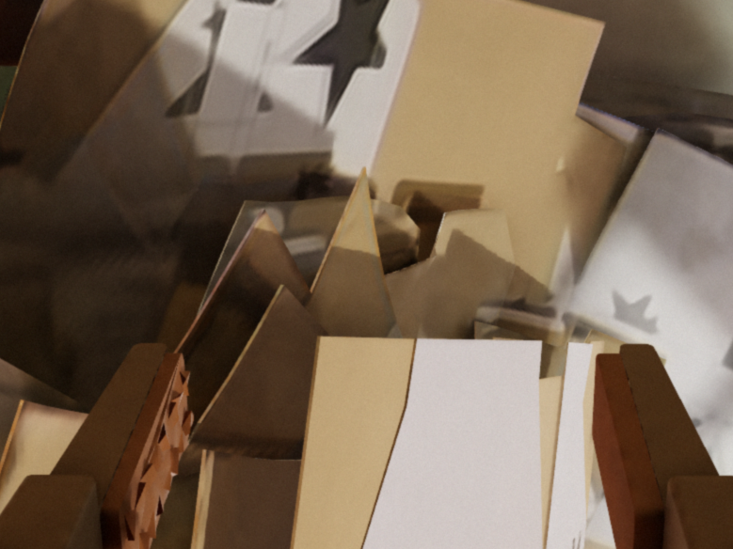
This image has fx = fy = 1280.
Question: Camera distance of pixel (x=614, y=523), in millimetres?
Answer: 143 millimetres

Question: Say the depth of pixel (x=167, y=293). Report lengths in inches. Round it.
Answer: 15 inches

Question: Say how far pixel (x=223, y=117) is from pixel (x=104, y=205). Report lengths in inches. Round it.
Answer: 2 inches

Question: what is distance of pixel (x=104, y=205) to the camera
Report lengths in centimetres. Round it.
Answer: 35 centimetres

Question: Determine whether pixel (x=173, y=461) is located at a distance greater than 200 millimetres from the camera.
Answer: no

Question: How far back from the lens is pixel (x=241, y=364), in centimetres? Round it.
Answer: 21 centimetres

